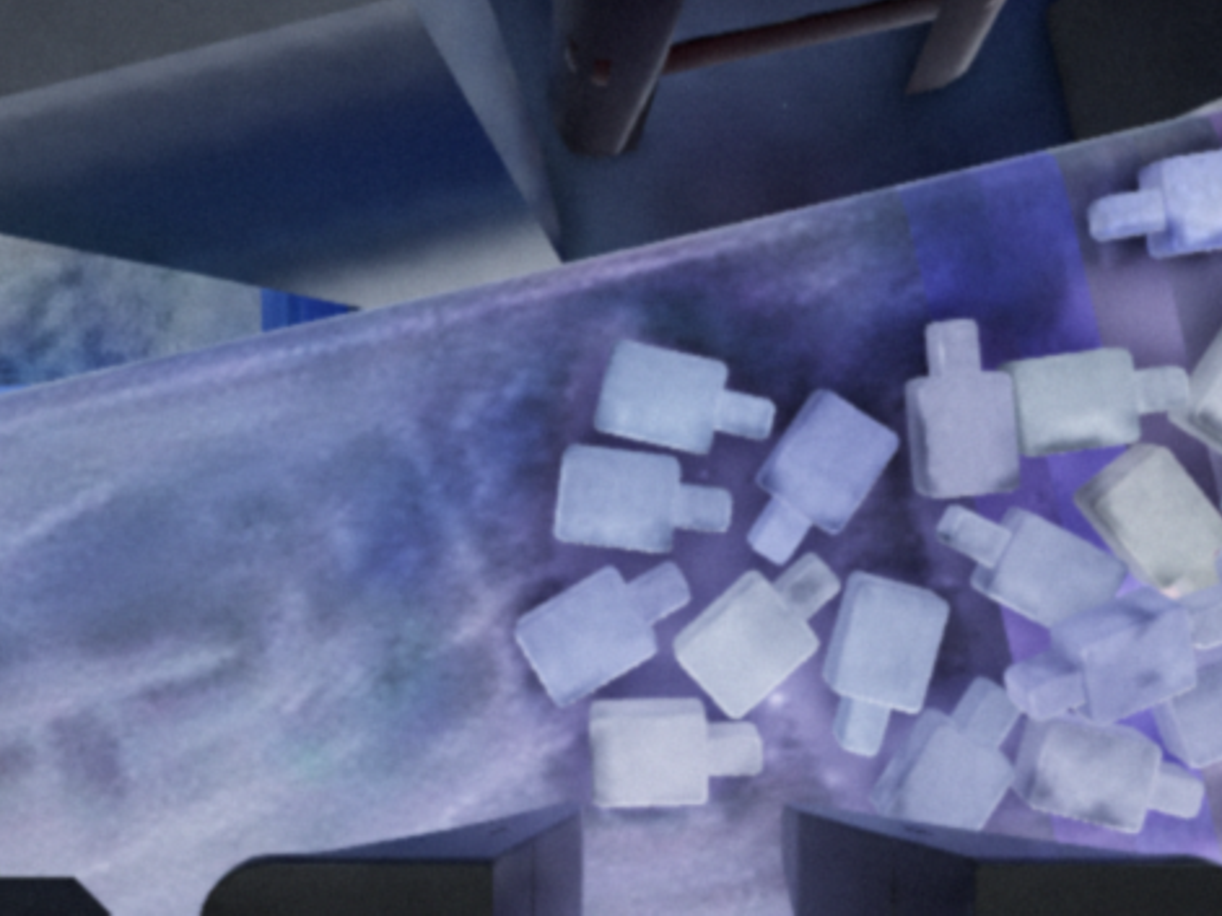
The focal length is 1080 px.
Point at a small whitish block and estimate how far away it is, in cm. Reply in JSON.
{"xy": [745, 634], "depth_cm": 19.6}
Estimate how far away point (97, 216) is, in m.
0.313
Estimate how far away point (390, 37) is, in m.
0.225
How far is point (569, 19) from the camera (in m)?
0.760
